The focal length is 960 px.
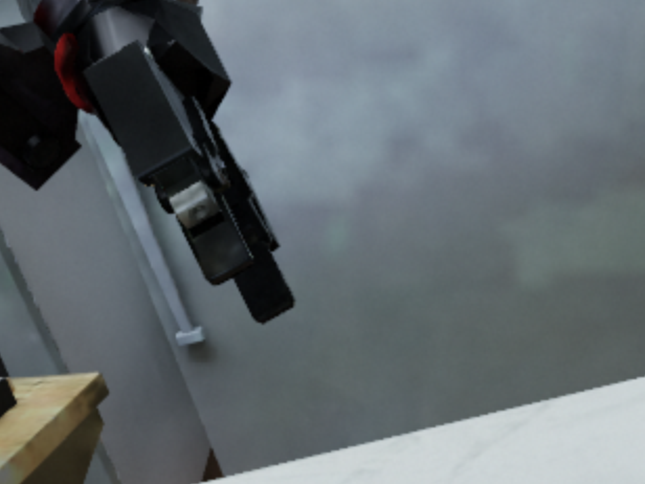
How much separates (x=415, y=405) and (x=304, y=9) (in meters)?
0.550

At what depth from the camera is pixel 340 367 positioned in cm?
131.2

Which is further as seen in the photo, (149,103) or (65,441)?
(65,441)

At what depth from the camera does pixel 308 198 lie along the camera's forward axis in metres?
1.232

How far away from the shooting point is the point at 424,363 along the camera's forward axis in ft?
4.276

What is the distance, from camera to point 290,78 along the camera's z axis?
1.181 metres

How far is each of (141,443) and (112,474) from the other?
0.484ft

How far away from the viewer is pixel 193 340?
129.1 cm

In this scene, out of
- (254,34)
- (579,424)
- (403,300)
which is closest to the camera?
(579,424)

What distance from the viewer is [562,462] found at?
0.235 meters

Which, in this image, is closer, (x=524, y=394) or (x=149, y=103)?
(x=149, y=103)

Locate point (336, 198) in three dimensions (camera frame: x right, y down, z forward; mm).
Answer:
(18, -56, 1229)

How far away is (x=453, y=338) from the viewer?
1288mm

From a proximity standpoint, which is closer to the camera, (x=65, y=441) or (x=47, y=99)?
(x=47, y=99)

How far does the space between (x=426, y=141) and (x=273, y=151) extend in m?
0.190

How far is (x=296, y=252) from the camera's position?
4.127ft

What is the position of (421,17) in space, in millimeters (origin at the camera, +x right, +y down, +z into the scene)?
(119, -267, 1146)

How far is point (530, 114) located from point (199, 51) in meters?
0.755

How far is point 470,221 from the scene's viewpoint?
4.034 feet

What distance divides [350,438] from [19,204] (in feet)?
2.014

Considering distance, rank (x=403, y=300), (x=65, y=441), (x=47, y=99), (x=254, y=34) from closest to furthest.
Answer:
(x=47, y=99) < (x=65, y=441) < (x=254, y=34) < (x=403, y=300)

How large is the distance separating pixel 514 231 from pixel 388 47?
0.286m

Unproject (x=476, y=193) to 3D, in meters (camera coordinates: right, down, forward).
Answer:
(0.196, -0.062, 1.217)
